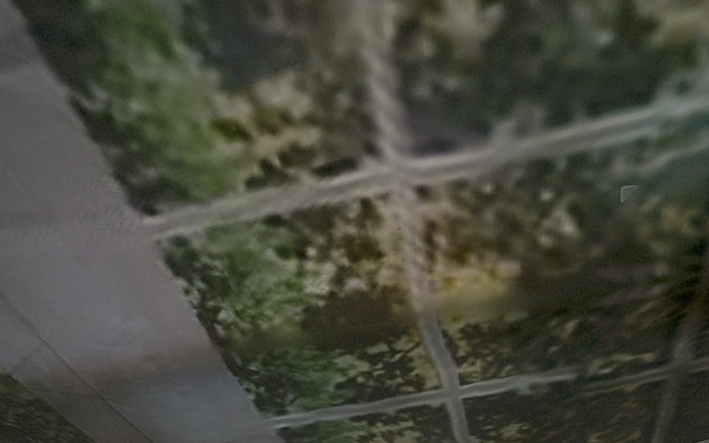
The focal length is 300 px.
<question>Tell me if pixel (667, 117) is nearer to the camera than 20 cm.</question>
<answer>yes</answer>
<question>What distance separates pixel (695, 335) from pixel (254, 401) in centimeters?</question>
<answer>The Euclidean distance from pixel (695, 335) to pixel (254, 401) measures 27.3 cm.</answer>
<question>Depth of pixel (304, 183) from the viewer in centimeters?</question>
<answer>The estimated depth of pixel (304, 183) from the camera is 14.0 cm.</answer>
